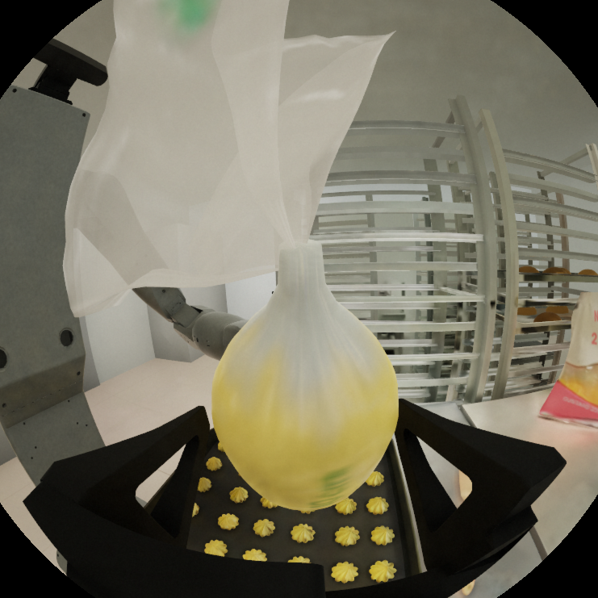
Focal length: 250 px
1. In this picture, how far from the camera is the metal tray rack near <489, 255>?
The metal tray rack near <489, 255> sits about 498 mm away.
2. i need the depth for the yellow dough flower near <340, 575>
The depth is 159 mm.
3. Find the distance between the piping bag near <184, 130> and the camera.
The depth is 29 mm.
